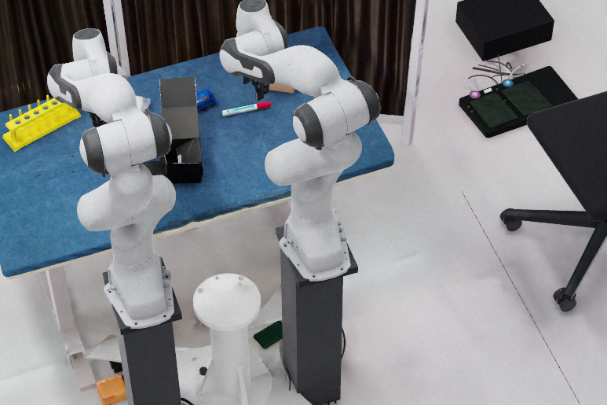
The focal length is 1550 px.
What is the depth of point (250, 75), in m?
3.943
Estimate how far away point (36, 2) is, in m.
4.659
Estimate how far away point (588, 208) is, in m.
4.676
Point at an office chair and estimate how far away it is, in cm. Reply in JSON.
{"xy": [565, 135], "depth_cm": 485.3}
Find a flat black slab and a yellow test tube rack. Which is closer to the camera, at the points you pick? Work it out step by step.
Flat black slab: pixel (514, 103), depth ≈ 558.3 cm
Yellow test tube rack: pixel (55, 121), depth ≈ 466.8 cm
Comparison: 466.8 < 558.3
Closer: yellow test tube rack
